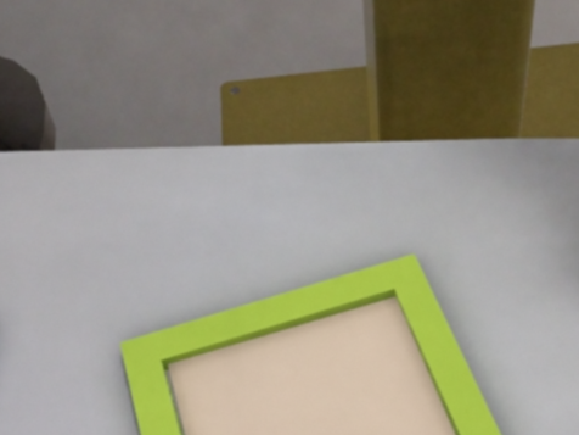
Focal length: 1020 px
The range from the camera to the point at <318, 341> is 54.0 cm.
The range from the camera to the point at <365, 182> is 62.3 cm.
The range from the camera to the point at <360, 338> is 53.8 cm.
